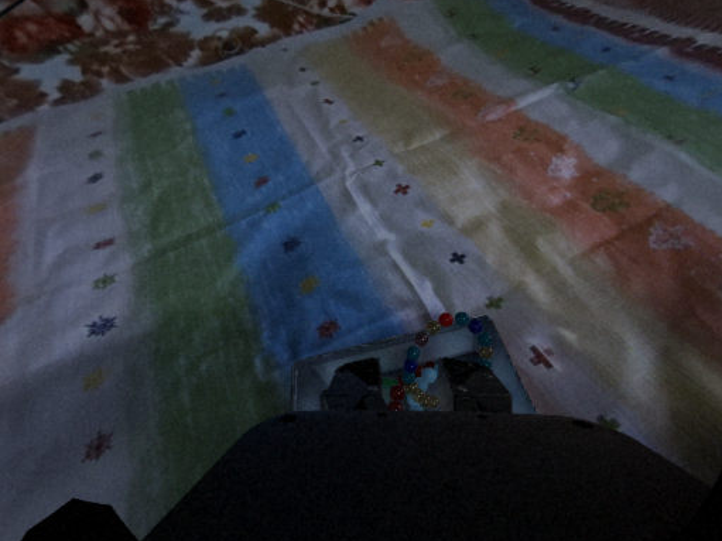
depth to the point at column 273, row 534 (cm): 4
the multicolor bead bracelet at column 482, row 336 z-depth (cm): 18
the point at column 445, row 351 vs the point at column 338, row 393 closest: point at column 338, row 393
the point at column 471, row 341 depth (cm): 23
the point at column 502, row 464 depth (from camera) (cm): 5
